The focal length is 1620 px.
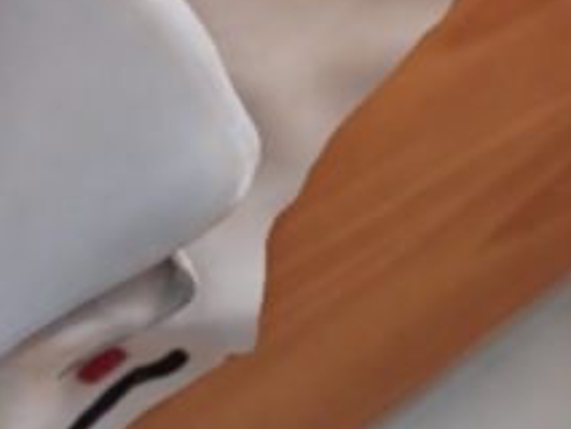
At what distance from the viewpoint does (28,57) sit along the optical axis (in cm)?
39.9

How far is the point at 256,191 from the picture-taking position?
518mm

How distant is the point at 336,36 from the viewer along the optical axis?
48.5 cm

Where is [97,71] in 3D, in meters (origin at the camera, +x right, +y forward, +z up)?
(-0.048, 0.414, 0.036)

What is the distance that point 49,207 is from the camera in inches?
17.05

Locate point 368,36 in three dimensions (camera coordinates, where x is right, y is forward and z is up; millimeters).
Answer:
(25, 490, 54)

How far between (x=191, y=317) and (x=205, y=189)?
0.262 ft

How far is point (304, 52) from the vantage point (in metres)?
0.483

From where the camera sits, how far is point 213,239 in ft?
1.694

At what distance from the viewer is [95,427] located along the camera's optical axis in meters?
0.566

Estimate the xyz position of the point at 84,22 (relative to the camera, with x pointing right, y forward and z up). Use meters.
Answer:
(-0.050, 0.402, 0.047)

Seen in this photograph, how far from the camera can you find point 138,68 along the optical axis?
16.59 inches

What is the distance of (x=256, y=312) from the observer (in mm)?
547
